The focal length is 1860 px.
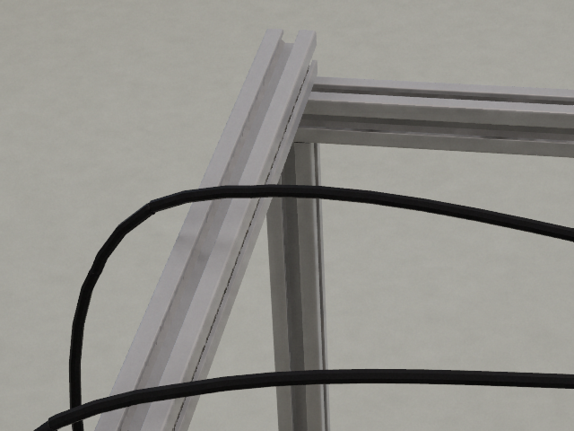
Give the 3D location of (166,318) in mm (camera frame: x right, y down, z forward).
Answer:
(-38, 32, 580)

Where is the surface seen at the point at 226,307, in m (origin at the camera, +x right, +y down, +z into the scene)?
(-0.020, 0.030, 0.599)

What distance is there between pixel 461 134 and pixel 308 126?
61 mm

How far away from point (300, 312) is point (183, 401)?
0.234 meters

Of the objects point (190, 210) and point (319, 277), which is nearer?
point (190, 210)

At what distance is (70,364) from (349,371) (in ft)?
0.574

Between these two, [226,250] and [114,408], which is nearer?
[114,408]

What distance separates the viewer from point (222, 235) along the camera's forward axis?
2.003 ft

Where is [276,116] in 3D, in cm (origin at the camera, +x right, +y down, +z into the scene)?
(-0.4, -3.6, 67.7)

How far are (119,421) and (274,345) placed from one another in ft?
0.885

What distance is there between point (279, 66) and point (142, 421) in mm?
221

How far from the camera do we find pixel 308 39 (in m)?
0.727

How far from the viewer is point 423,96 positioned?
28.94 inches

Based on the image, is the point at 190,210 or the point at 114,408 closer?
the point at 114,408

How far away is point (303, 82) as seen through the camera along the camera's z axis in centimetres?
73.1

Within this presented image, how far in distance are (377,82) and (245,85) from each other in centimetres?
6.6

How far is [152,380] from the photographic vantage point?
21.88 inches

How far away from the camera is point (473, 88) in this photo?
0.730 meters

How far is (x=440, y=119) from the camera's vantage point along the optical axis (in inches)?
28.44

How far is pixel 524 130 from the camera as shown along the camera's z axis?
0.725m

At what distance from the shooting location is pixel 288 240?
0.773m

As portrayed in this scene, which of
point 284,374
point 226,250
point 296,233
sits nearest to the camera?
point 284,374

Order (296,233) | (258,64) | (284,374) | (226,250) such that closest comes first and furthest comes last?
(284,374) < (226,250) < (258,64) < (296,233)
